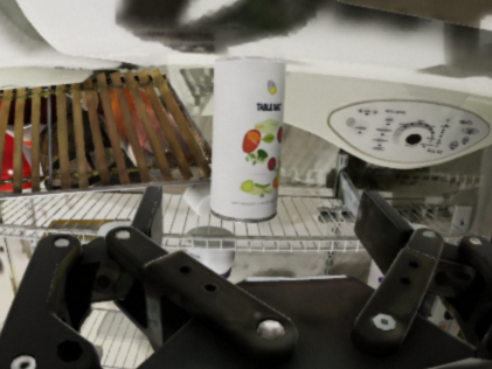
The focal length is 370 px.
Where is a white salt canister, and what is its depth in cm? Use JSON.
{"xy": [250, 169], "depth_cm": 20.2}
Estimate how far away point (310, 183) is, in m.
0.945
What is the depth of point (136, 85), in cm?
33.0
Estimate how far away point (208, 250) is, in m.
0.678
